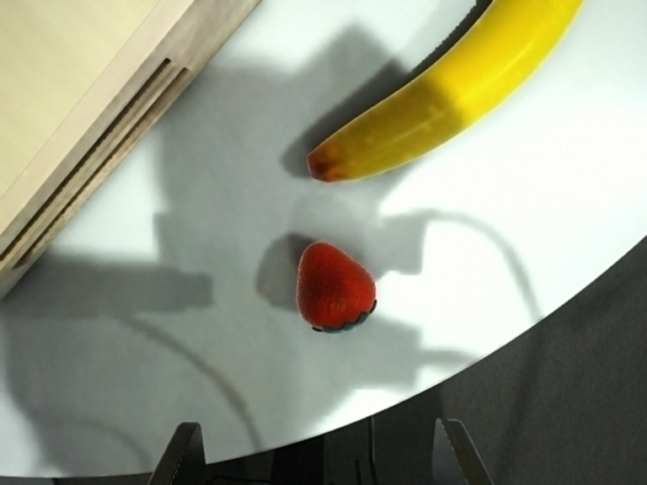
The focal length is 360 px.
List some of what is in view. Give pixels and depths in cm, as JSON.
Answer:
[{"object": "yellow banana", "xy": [523, 50], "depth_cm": 15.2}, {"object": "red strawberry", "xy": [330, 309], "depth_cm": 17.9}]

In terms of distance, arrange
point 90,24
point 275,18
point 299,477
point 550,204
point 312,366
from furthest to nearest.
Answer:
1. point 299,477
2. point 312,366
3. point 550,204
4. point 275,18
5. point 90,24

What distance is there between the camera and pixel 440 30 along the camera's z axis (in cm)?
18.3

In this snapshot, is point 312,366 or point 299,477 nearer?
point 312,366

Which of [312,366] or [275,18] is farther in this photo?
[312,366]

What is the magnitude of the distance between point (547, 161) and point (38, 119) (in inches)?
9.74

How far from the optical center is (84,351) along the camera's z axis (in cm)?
23.5

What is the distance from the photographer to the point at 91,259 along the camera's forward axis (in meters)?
0.217

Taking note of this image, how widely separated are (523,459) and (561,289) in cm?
130.3

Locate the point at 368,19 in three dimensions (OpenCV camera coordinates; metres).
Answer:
(0.023, -0.113, 0.182)

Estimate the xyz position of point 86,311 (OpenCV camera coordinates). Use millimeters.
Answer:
(-150, 44, 227)

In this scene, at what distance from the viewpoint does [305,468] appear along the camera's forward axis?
525 mm

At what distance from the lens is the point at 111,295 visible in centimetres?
22.4

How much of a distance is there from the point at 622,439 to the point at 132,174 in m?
1.614

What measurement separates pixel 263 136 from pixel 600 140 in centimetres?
18.7

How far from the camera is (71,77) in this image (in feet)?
0.458

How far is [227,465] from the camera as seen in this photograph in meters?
1.194

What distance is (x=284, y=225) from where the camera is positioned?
0.693ft
